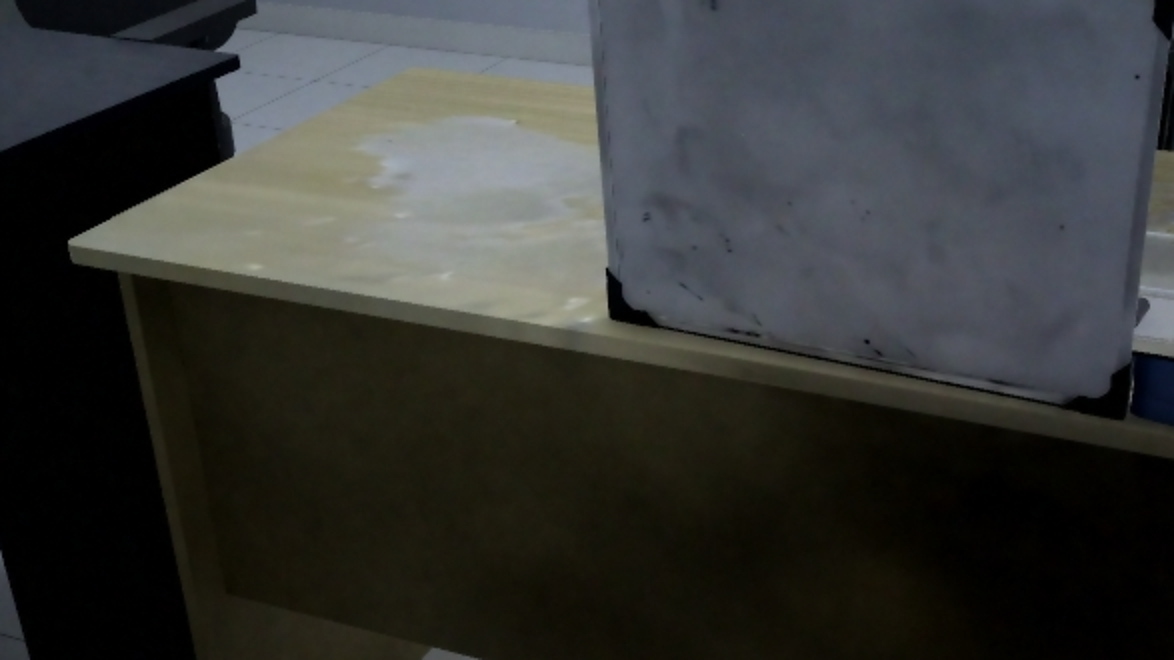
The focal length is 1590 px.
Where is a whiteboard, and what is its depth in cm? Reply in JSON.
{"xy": [1015, 169], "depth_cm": 104.7}
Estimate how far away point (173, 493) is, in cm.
157.1
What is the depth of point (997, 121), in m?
1.036
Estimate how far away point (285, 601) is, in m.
1.649
